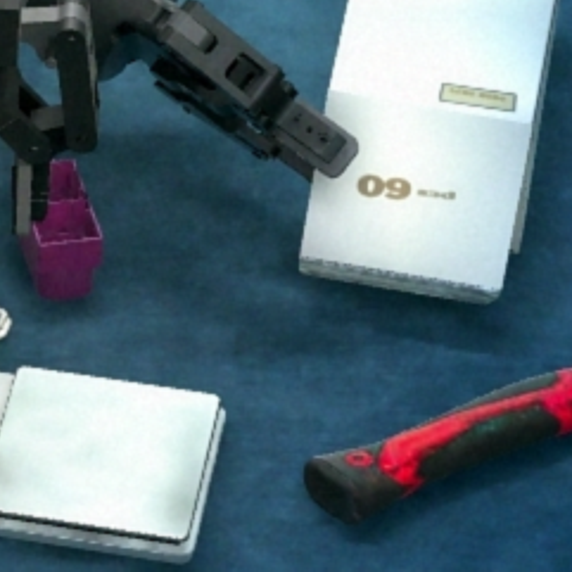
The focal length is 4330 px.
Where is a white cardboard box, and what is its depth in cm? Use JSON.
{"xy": [437, 143], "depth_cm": 208.2}
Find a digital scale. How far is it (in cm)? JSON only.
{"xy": [60, 490], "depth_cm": 196.8}
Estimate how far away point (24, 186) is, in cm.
165.8
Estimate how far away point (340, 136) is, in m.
2.039
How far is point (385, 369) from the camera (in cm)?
206.3
